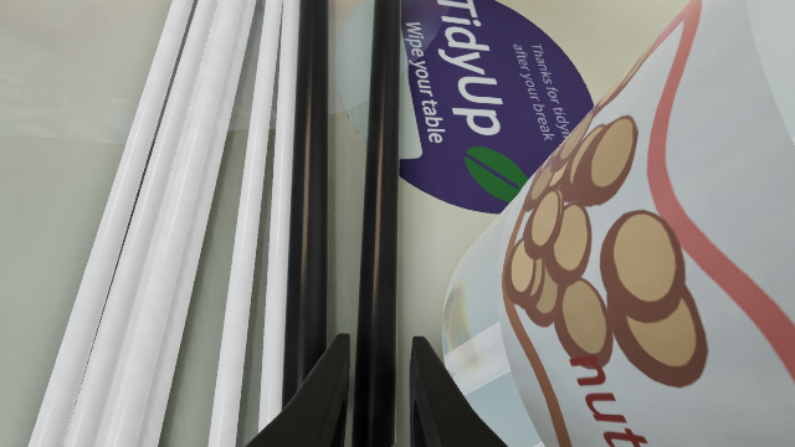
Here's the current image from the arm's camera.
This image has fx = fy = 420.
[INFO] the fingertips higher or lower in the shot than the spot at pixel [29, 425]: Higher.
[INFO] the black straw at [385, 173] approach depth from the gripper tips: 4.5 centimeters.
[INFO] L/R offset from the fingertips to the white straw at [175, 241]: 5.3 centimeters to the left.
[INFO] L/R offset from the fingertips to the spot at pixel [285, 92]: 3.3 centimeters to the left.
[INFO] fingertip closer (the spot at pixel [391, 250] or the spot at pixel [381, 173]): The spot at pixel [391, 250].
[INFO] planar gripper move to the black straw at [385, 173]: 0.1 centimeters to the right; 3.1 centimeters up.
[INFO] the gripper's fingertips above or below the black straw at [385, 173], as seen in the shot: Below.
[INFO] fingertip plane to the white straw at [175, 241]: 1.5 centimeters.
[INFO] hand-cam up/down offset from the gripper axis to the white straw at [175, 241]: 2.5 centimeters up.
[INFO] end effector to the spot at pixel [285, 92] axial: 6.7 centimeters.
